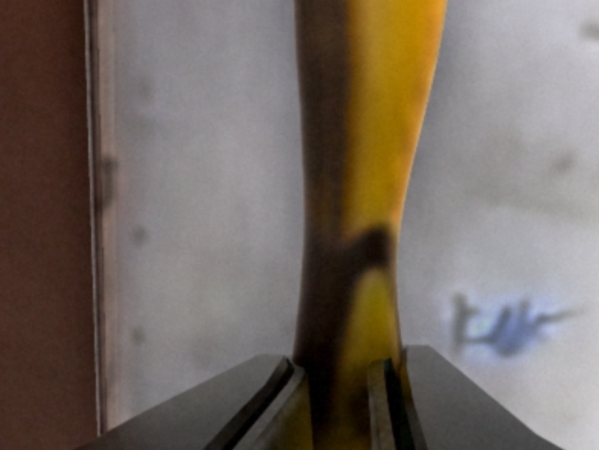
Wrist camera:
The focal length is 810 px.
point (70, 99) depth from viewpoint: 0.099 meters.
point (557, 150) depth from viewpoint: 0.091 meters.
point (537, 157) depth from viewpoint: 0.092 meters.
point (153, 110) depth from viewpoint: 0.095 meters.
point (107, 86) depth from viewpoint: 0.093 meters.
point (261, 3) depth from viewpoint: 0.088 meters.
